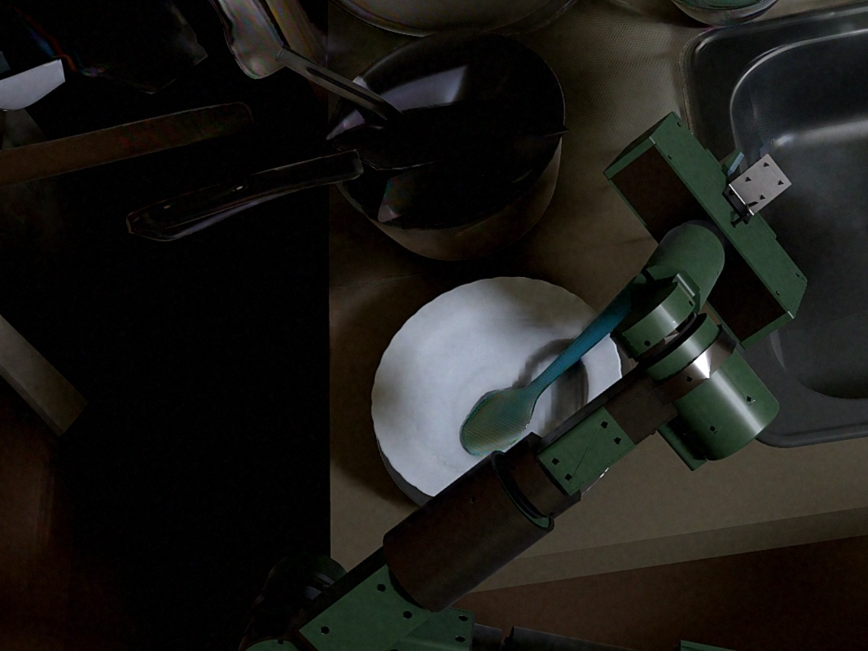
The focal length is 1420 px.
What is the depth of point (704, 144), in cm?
128.0
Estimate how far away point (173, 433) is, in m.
2.27
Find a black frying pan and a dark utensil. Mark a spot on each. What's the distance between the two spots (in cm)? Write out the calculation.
Black frying pan: pixel (447, 156), depth ≈ 115.8 cm
Dark utensil: pixel (288, 60), depth ≈ 126.3 cm
Difference in the image plane ≈ 17.6 cm
Depth difference = 126.3 - 115.8 = 10.5 cm
Straight-line distance = sqrt(difference in the image plane^2 + depth difference^2) = sqrt(17.6^2 + 10.5^2) = 20.5 cm
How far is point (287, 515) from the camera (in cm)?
220.6
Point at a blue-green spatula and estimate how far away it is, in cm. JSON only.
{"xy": [505, 412], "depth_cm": 115.9}
